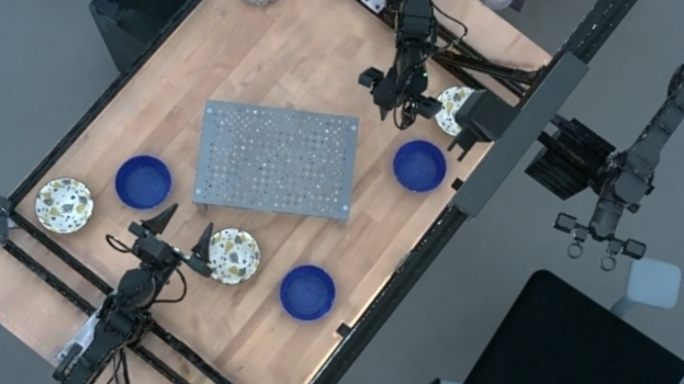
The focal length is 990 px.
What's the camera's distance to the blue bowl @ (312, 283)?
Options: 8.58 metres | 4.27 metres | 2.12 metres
2.12 metres
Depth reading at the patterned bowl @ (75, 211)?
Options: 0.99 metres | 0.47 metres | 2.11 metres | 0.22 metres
2.11 metres
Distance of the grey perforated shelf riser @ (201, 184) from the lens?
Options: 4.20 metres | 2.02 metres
2.02 metres
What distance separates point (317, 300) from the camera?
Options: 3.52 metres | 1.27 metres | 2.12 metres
2.12 metres
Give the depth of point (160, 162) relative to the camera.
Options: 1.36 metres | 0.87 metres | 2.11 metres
2.11 metres
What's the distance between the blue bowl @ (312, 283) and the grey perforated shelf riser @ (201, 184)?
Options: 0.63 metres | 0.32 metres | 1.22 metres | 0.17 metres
0.32 metres
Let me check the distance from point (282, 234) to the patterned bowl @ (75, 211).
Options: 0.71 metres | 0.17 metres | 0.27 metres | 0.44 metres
0.44 metres
